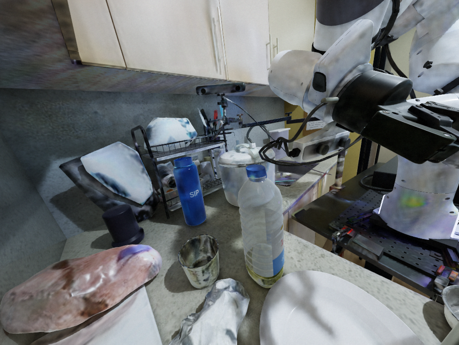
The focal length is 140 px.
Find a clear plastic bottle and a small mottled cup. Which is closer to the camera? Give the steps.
Clear plastic bottle: pixel (254, 213), depth: about 27.1 cm
Small mottled cup: pixel (194, 259), depth: about 40.9 cm
Compare the depths: 27.1 < 40.9
Answer: clear plastic bottle
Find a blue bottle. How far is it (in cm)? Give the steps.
Pixel: (186, 186)
Endpoints: (182, 157), (198, 224)
Apparent size = sqrt((198 - 182)^2 + (224 - 157)^2) = 69 px
Real size: about 27.7 cm
Depth = focal length * real size / apparent size = 140 * 27.7 / 69 = 56.2 cm
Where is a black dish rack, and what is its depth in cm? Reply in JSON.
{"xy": [150, 154], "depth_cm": 58.5}
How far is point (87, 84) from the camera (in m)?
0.53
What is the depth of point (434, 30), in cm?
37.2
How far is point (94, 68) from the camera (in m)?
0.43
